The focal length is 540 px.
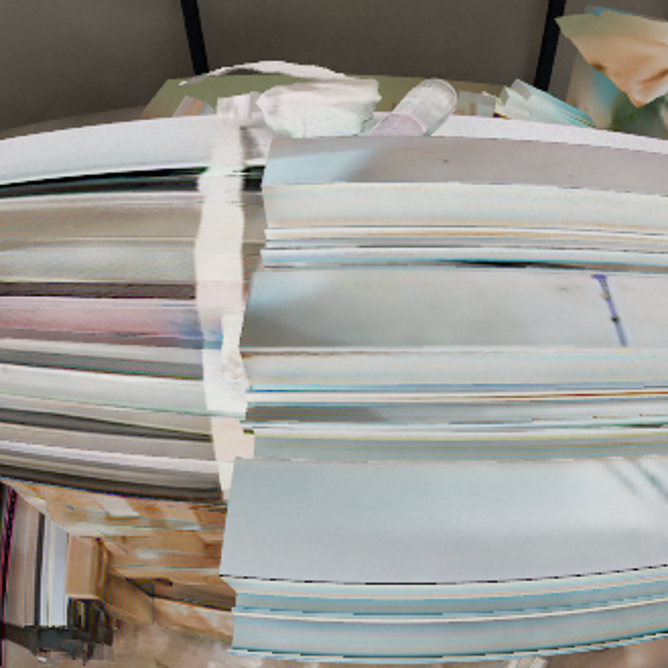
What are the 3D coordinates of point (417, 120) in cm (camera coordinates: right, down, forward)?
(6.5, -17.0, 40.6)

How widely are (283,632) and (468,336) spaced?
0.12 m

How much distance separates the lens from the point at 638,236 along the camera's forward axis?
235mm

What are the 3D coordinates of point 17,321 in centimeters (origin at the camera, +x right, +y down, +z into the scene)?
(-30.1, -1.3, 45.6)

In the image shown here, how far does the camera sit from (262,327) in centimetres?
20.7

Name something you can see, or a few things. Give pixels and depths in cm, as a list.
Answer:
- crumpled white cloth (331, 92): 43.5 cm
- long white profile (421, 571): 14.7 cm

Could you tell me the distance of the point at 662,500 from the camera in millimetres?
153

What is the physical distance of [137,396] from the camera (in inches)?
17.15

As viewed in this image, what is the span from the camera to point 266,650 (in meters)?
0.16

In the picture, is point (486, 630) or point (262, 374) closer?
point (486, 630)

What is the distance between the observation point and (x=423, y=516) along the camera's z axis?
158mm

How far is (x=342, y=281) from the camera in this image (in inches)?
8.68

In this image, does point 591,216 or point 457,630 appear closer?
point 457,630

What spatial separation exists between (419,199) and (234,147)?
272mm

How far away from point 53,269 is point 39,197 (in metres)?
0.09

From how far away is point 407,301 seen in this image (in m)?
0.21

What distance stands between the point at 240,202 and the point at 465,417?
0.30 metres
